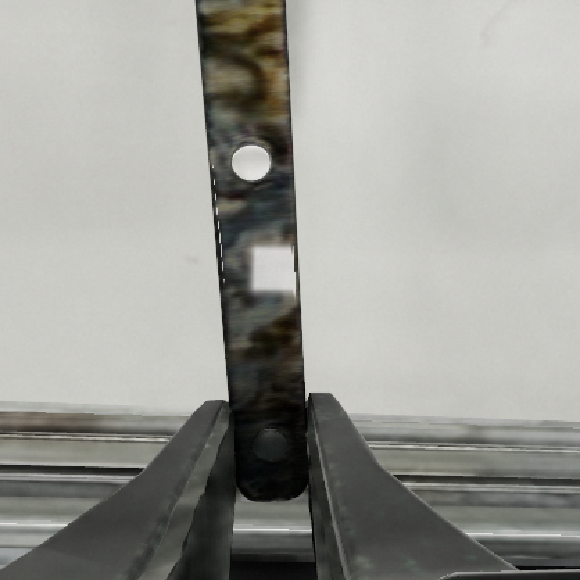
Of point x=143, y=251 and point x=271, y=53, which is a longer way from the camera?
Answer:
point x=143, y=251
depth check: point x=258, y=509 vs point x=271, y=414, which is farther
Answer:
point x=258, y=509
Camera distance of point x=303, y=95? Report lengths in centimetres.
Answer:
19.1 centimeters
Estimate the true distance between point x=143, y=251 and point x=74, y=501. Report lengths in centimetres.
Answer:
8.8 centimeters
